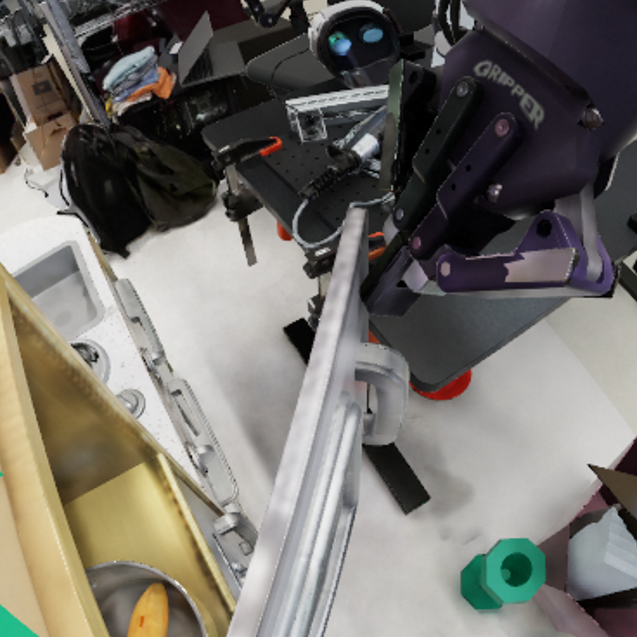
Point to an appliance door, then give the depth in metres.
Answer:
(293, 570), 0.159 metres

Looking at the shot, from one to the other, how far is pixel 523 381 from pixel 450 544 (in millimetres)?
479

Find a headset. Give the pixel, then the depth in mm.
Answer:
(334, 32), 761 mm

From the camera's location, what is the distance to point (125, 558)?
0.354 metres

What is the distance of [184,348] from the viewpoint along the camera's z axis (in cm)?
138.8

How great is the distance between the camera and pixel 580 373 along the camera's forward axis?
4.108ft

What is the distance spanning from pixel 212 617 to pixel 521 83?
386mm

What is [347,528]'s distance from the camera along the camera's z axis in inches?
12.65

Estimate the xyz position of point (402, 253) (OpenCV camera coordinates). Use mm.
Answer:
(34, -26, 196)

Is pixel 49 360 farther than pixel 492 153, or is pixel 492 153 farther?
pixel 49 360

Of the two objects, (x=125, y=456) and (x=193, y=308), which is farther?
(x=193, y=308)

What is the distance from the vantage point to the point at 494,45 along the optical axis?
151 millimetres

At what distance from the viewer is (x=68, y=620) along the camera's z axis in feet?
0.361

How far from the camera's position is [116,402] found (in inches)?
13.08

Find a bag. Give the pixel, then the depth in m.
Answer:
[167,167], 1.496 m

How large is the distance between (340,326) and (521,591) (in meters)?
0.851

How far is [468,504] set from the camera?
3.523ft

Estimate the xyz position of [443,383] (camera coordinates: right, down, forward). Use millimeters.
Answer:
(130, 64, 493)

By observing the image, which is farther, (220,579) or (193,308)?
(193,308)

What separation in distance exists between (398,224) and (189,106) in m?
1.610
